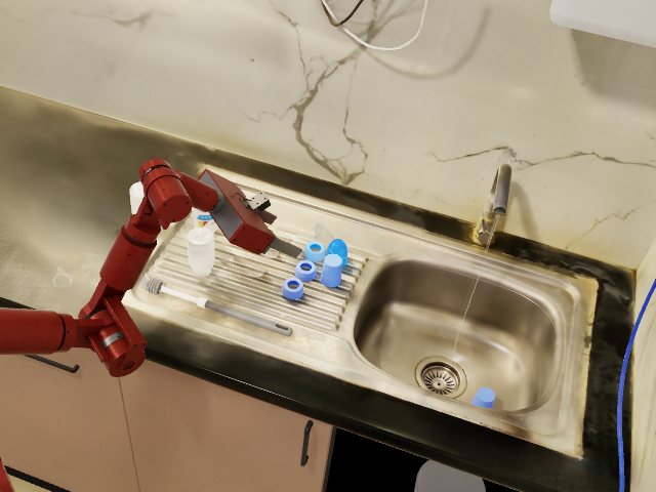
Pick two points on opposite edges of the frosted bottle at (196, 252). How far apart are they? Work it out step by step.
Physical size ≈ 5.2 cm
Edges: (187, 252), (214, 252)
Apparent size = 214 - 187 = 27 px
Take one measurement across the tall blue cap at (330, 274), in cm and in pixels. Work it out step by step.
Physical size ≈ 7.0 cm
Edges: (330, 287), (332, 254)
Apparent size = sqrt((332 - 330)^2 + (287 - 254)^2) = 33 px
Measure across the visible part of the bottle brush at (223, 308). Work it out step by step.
Physical size ≈ 31.9 cm
Edges: (141, 282), (292, 330)
Apparent size = sqrt((292 - 141)^2 + (330 - 282)^2) = 158 px
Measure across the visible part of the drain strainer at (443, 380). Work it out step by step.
Physical size ≈ 8.2 cm
Edges: (421, 380), (458, 380)
Apparent size = 458 - 421 = 37 px
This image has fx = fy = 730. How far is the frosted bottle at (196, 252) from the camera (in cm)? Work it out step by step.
Depth = focal length * physical size / apparent size = 730 * 5.2 / 27 = 140.6 cm
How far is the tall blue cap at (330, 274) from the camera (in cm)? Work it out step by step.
Depth = focal length * physical size / apparent size = 730 * 7.0 / 33 = 154.8 cm
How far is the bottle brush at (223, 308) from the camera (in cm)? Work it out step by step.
Depth = focal length * physical size / apparent size = 730 * 31.9 / 158 = 147.4 cm
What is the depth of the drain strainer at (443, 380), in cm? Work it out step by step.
Depth = focal length * physical size / apparent size = 730 * 8.2 / 37 = 161.8 cm
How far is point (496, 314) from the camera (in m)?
1.607
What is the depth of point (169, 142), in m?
1.803
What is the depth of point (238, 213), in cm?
118.0
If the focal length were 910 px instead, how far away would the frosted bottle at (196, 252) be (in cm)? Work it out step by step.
Depth = focal length * physical size / apparent size = 910 * 5.2 / 27 = 175.3 cm
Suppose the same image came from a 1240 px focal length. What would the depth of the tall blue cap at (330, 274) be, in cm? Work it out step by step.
Depth = focal length * physical size / apparent size = 1240 * 7.0 / 33 = 263.0 cm
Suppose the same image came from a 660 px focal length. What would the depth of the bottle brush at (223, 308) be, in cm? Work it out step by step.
Depth = focal length * physical size / apparent size = 660 * 31.9 / 158 = 133.3 cm
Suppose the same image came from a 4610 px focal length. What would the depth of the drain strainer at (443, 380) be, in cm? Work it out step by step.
Depth = focal length * physical size / apparent size = 4610 * 8.2 / 37 = 1021.7 cm
